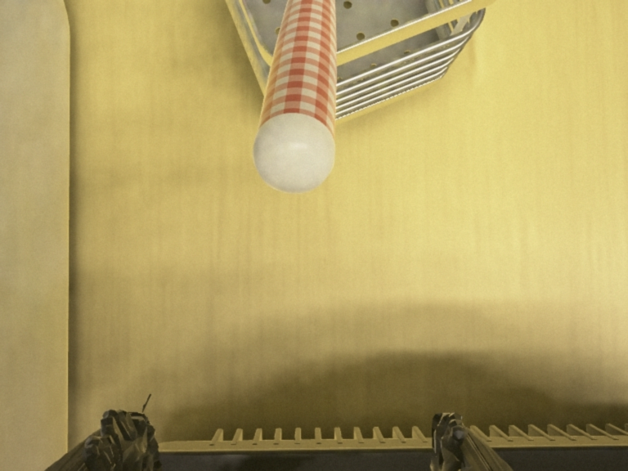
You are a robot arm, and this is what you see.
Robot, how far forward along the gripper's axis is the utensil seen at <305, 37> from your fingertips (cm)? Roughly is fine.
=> About 8cm.
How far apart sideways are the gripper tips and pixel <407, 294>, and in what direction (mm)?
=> Right: 37mm.
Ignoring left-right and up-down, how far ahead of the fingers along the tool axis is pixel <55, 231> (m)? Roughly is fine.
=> About 0.15m.
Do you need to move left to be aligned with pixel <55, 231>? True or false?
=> True.
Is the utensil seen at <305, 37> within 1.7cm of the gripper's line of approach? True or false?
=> False.
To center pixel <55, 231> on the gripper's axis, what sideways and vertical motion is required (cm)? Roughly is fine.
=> Left: 9cm and down: 4cm.
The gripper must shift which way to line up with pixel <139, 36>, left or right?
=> Left.
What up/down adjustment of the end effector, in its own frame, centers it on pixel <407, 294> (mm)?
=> Down: 78mm.
